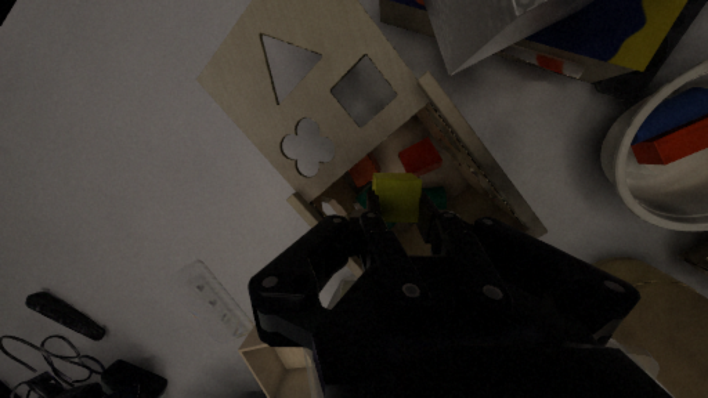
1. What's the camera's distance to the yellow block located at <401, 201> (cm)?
Looks like 15.4 centimetres.
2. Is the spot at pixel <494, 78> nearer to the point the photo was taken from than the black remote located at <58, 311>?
yep
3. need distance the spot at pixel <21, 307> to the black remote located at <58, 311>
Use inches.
They're about 7.1 inches apart.
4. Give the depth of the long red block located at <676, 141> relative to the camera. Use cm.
Maybe 22.1 centimetres.
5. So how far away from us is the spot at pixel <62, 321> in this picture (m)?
The camera is 0.511 metres from the spot at pixel <62, 321>.
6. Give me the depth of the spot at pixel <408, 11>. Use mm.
222 millimetres, roughly.
